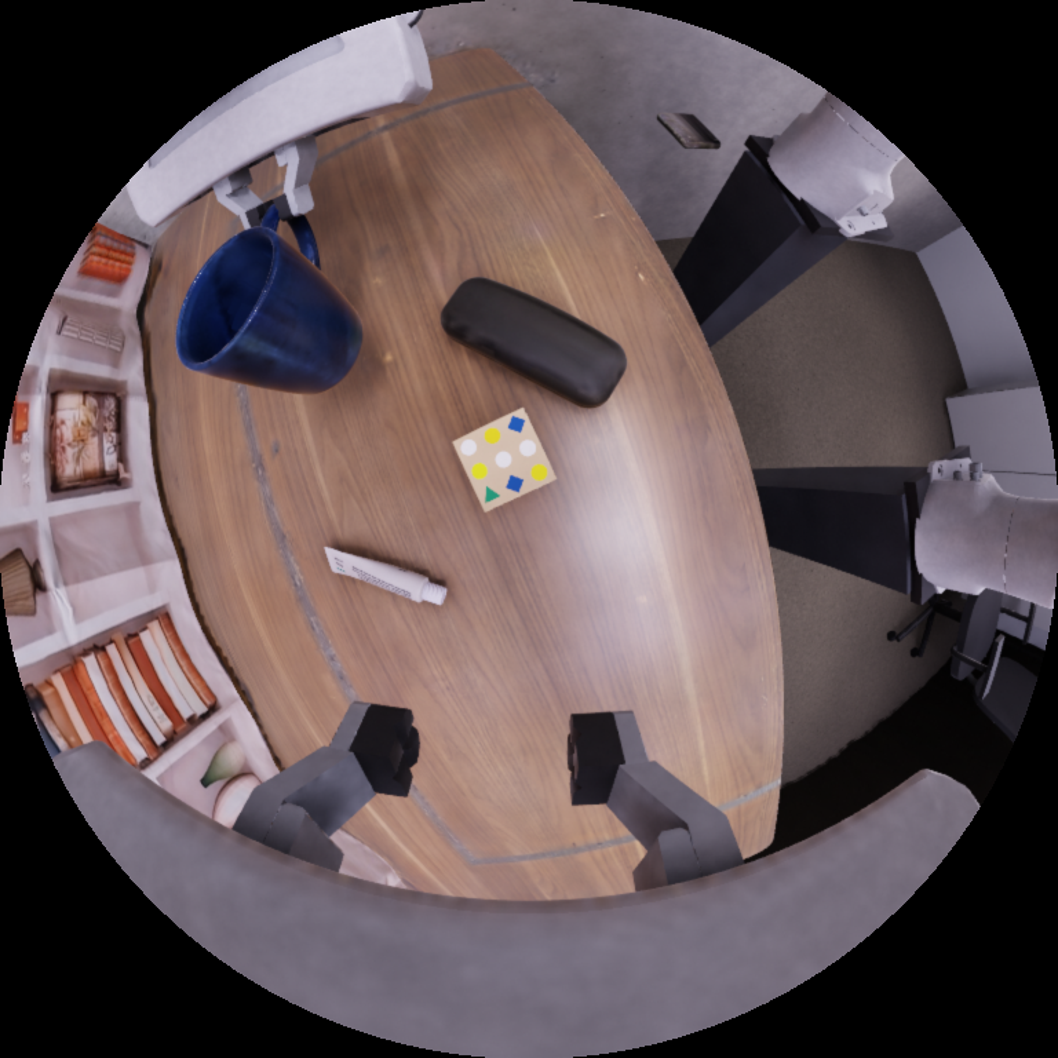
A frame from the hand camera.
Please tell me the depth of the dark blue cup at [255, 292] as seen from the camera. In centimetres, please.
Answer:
~14.8 cm.
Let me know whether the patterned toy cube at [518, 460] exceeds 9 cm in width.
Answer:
No.
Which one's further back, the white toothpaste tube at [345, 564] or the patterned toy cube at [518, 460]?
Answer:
The white toothpaste tube.
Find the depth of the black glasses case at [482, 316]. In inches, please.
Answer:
~10.0 in.
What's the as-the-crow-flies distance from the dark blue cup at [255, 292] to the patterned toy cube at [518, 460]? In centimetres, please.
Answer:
~21.7 cm.
